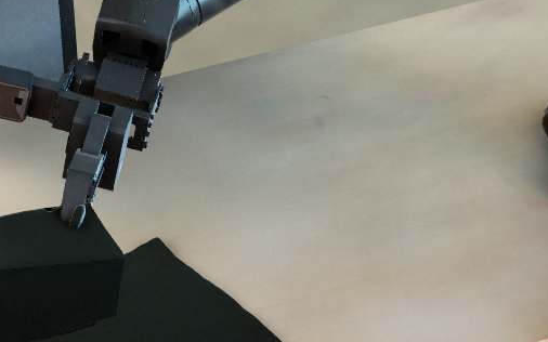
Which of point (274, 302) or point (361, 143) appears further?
point (361, 143)

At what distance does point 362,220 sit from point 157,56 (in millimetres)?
299

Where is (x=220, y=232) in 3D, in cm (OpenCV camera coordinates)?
(-5.7, 6.5, 318.6)

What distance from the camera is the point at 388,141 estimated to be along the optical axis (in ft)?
10.843

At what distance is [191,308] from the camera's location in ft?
10.115

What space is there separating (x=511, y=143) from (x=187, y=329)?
1.530 ft

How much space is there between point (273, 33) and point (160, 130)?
1.413 m

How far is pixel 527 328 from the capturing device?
10.021 ft

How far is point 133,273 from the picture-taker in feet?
10.269

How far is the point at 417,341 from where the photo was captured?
304.2 centimetres

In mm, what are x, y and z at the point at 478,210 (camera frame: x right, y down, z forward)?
(219, 42, 3206)

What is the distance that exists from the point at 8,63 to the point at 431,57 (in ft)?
1.694

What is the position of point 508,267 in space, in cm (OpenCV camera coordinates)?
(24.6, 10.2, 313.0)

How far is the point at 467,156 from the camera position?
328.0cm

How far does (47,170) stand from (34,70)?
32.8 centimetres

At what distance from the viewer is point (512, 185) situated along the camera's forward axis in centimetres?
323.8

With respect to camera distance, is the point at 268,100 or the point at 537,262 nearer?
the point at 537,262

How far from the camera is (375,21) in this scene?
4745mm

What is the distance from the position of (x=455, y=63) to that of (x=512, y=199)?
0.255 metres

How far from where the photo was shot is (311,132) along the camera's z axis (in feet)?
10.893

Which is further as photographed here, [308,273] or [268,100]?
[268,100]
